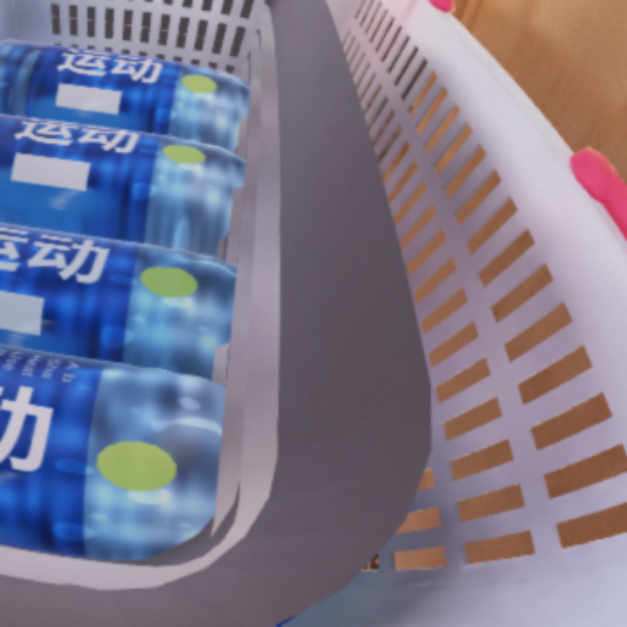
Which one's further back, the surface at column 512, row 403 or the surface at column 573, row 356? Tell me briefly. The surface at column 573, row 356 is farther.
Which one's further back, the surface at column 14, row 167 or the surface at column 11, row 328? Tell me briefly. The surface at column 14, row 167 is farther.
Which one's further back, the surface at column 342, row 23 or the surface at column 177, row 232? Tell me briefly. The surface at column 342, row 23 is farther.
camera to the surface at column 429, row 235 distance pls
Give it in m. Tell me briefly. The camera is 0.190 meters from the surface at column 429, row 235.
